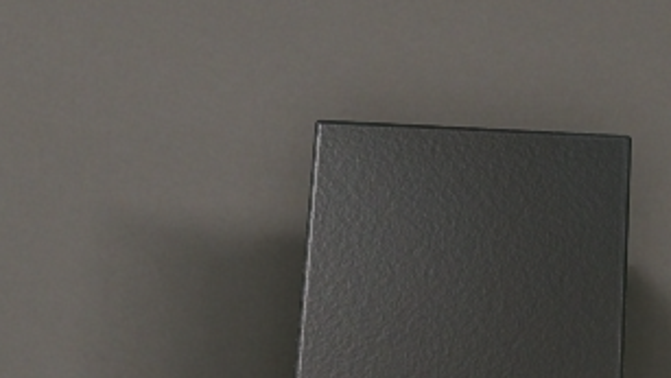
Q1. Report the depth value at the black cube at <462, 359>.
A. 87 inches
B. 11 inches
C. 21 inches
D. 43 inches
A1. B

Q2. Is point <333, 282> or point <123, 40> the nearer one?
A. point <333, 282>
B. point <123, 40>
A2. A

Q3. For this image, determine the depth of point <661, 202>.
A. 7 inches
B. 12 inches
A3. B

